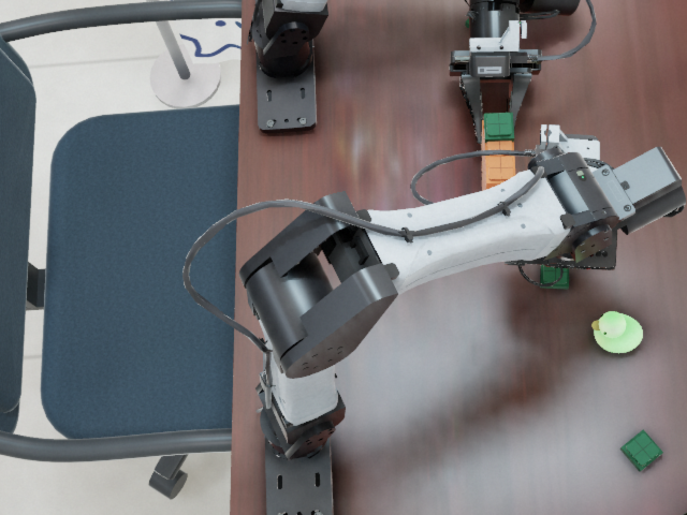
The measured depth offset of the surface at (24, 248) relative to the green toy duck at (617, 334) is 0.28 m.
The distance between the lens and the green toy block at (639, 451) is 1.20 m.
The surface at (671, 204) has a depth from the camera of 1.01 m.
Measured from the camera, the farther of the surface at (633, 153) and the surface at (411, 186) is the surface at (633, 153).
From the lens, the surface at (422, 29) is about 1.41 m away.
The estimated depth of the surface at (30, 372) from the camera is 2.08 m.
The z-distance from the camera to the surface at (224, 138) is 1.68 m.
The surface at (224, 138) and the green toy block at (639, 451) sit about 0.78 m from each other.
